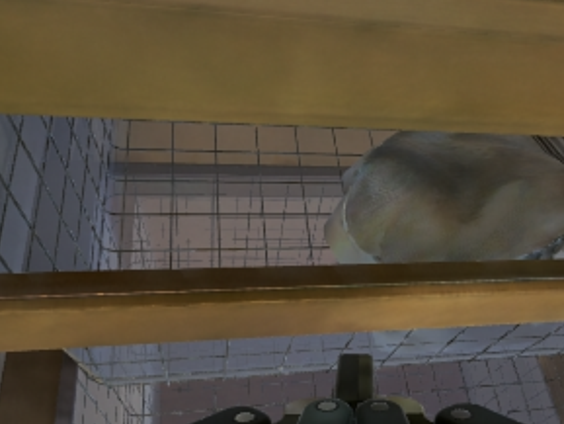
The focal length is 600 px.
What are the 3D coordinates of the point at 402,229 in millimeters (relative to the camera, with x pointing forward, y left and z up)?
(429, -89, -13)

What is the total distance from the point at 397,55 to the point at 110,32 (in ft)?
0.207

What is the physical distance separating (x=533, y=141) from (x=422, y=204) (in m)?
0.180

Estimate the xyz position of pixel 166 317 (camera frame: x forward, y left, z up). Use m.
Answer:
(0.236, 0.044, -0.041)

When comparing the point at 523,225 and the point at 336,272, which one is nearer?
the point at 336,272

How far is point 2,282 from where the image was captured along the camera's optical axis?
22.5 centimetres

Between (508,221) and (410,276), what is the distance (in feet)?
0.626

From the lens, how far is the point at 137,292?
22.8 centimetres

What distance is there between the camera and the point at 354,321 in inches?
10.07

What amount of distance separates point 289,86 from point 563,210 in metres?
0.312

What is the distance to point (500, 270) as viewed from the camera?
0.250 m

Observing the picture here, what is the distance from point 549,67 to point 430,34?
0.035m

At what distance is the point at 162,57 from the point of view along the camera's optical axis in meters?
0.138

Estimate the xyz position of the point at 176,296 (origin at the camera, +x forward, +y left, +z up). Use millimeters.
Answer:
(231, 39, -32)

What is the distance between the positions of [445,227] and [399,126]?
27.4 centimetres

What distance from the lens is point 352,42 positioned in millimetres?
137

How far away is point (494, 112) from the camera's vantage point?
0.157m

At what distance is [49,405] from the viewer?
1.379 feet

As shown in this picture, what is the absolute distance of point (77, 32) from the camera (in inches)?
5.18
